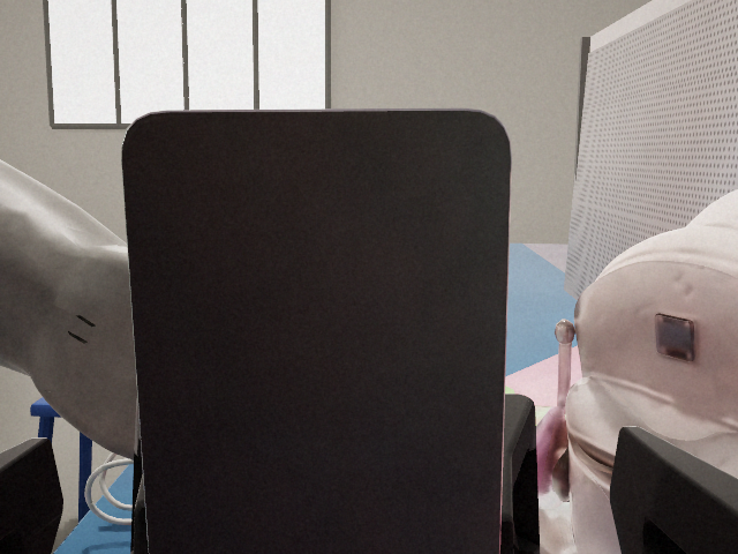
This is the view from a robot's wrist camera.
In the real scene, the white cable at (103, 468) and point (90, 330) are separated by 22 cm, point to point.
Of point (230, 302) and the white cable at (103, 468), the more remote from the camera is the white cable at (103, 468).
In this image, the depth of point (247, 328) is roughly 17 cm.
